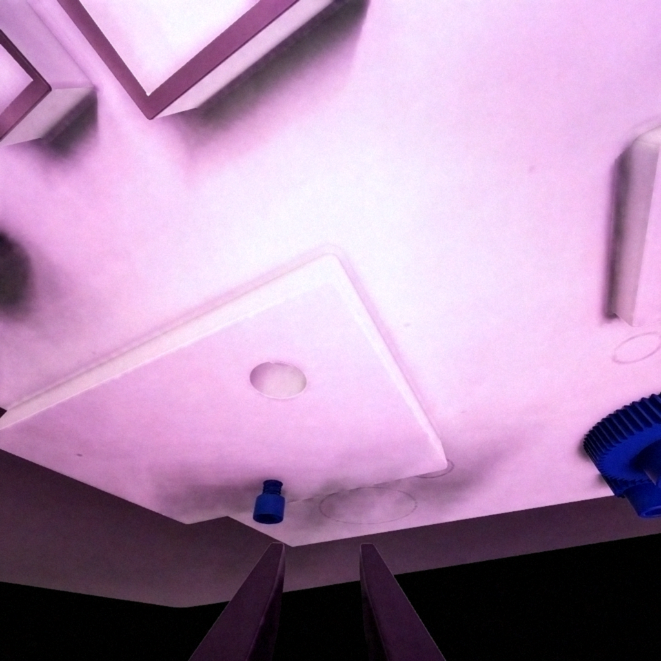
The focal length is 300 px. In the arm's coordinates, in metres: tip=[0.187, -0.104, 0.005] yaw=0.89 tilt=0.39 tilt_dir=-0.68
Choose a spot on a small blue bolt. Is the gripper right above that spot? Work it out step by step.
Small blue bolt: pixel (266, 508)
Spot straight below the gripper: (324, 448)
Offset right in the image ~ -0.024 m
Offset up in the image ~ -0.026 m
Image right, in the arm's axes = (cos(yaw), sin(yaw)) = (cos(0.89), sin(0.89)) = (0.629, 0.777)
Image up, in the arm's axes = (-sin(yaw), cos(yaw)) = (-0.777, 0.629)
Move = offset right * image right + offset up * image up = -0.024 * (0.629, 0.777) + (-0.026) * (-0.777, 0.629) = (0.005, -0.035) m
New position = tip + move = (0.187, -0.104) + (0.005, -0.035) = (0.192, -0.139) m
Distance to move = sqrt(0.005**2 + (-0.035)**2) = 0.035 m
Lined up (within 0.02 m)? 0.035 >= 0.02, so no
